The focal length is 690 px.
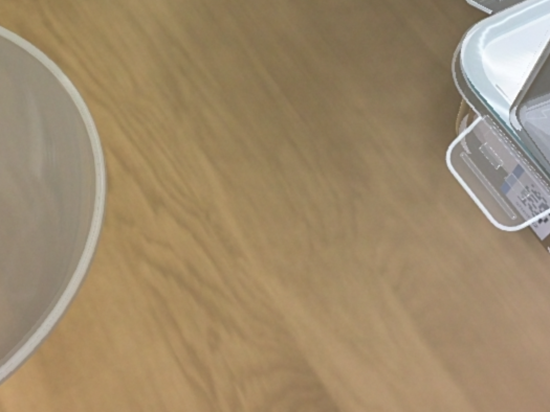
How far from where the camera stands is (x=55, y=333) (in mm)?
287

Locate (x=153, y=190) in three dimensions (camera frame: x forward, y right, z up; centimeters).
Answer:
(32.3, -5.7, 0.7)

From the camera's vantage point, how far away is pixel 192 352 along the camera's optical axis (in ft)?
0.947

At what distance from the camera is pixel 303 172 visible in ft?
1.102

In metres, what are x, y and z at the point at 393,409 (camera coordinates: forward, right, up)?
(0.286, 0.049, -0.084)

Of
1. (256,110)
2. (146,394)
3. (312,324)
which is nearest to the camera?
(146,394)

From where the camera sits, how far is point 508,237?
330 mm

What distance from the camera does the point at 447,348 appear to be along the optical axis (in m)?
0.301

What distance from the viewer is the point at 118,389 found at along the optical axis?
278 millimetres

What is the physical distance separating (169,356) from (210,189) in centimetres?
8.2

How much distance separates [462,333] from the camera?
0.305 metres

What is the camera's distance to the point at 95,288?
29.8 centimetres

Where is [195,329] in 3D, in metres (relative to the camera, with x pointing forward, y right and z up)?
(0.293, -0.034, -0.053)

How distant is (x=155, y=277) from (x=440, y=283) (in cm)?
12.8

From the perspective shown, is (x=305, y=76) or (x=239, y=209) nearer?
(x=239, y=209)

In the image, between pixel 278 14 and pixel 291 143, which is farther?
pixel 278 14

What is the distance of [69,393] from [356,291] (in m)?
0.129

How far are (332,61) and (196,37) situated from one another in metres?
0.073

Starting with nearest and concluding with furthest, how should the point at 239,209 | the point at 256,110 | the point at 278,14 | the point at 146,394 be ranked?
the point at 146,394 < the point at 239,209 < the point at 256,110 < the point at 278,14

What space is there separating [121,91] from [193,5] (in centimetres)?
6.9

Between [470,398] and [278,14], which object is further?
[278,14]

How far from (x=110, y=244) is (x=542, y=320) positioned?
0.195 m

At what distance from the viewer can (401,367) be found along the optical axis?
0.967 feet
